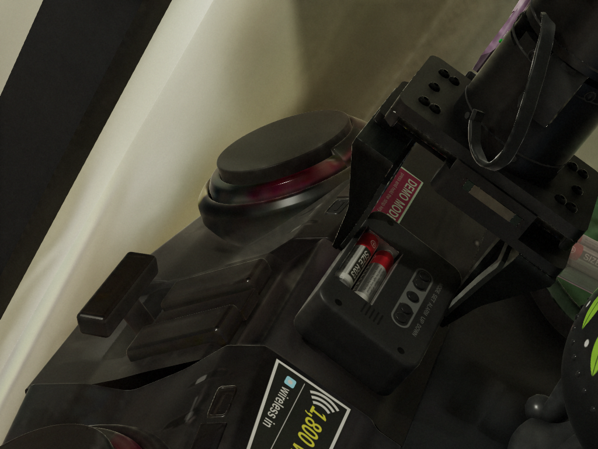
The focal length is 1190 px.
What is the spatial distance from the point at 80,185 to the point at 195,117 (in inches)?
10.20

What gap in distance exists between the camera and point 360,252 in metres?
0.58

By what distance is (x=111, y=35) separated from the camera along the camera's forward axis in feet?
2.37

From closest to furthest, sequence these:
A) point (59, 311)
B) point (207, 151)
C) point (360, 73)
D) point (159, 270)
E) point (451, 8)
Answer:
point (159, 270) → point (451, 8) → point (360, 73) → point (207, 151) → point (59, 311)

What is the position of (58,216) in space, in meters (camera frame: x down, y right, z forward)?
(-0.008, -0.245, 1.213)

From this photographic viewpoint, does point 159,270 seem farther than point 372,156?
Yes

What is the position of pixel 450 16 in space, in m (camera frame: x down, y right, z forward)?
(-0.132, 0.096, 0.754)

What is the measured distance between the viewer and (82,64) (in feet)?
2.43

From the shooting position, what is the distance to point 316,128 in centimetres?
72.7

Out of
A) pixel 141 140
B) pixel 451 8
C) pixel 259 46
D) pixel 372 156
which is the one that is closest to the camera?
pixel 372 156

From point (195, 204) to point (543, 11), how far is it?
514mm

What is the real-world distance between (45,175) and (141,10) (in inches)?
5.85

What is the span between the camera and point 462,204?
1.743ft

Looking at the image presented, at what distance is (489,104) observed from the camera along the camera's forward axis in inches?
20.42

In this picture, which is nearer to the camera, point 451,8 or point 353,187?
point 353,187

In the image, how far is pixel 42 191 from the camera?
80.6 centimetres

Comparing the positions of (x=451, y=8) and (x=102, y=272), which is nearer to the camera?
(x=451, y=8)

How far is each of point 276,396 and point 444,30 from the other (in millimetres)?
324

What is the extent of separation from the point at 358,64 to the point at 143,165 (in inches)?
10.63

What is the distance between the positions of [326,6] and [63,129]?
8.09 inches

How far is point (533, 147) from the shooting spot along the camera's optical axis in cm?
51.6

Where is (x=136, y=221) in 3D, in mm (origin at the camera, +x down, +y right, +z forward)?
(-2, -142, 1036)

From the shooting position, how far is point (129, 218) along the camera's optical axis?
41.07 inches
